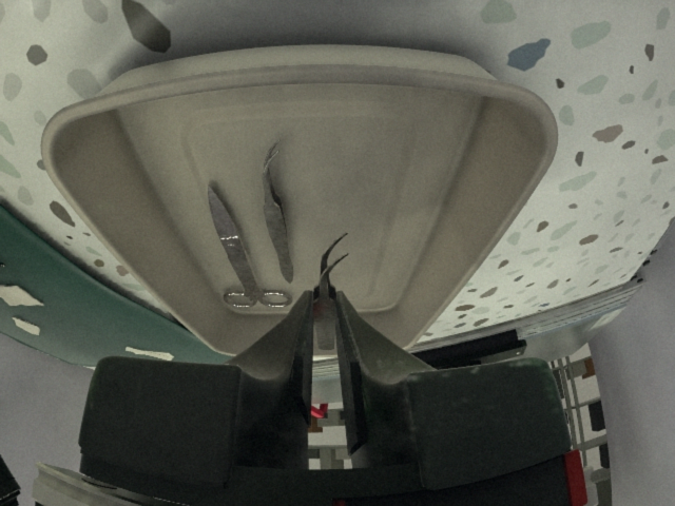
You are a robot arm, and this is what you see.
<question>The silver scissors at <242, 263> is how far from the camera? Use inches.</question>
<answer>7.4 in from the camera.</answer>
<question>Give an estimate of the distance between the silver scissors at <242, 263> and the silver instrument at <324, 331>. Use inches.</question>
<answer>Just about 2.7 in.</answer>
<question>Which is closer: pixel <138, 275>, pixel <126, 116>?</question>
<answer>The closer one is pixel <126, 116>.</answer>
